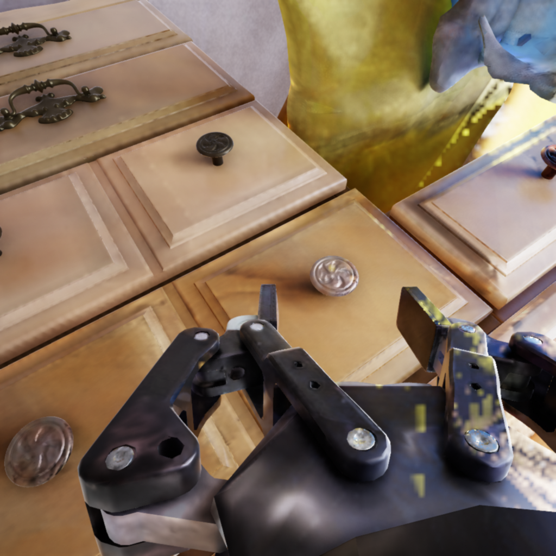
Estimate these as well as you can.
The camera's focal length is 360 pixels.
The fingertips will meet the drawer seen at (111, 210) after a gripper-frame move of 164 mm left, 15 mm up and 139 mm forward.
In the gripper frame, the vertical correction needed to align with pixel (193, 201) is 22 mm up.
In the end effector's own frame, reaching pixel (34, 324) takes a move of 189 mm left, 43 mm down and 53 mm forward.
Pixel (193, 201) has a depth from the camera of 290 mm.
The sideways and vertical offset from the gripper's axis to pixel (64, 358) is 159 mm left and 53 mm down.
The approach-axis offset between the TCP and pixel (64, 358) is 29 mm.
The left-right offset of pixel (193, 201) with respect to the end effector is 95 mm left.
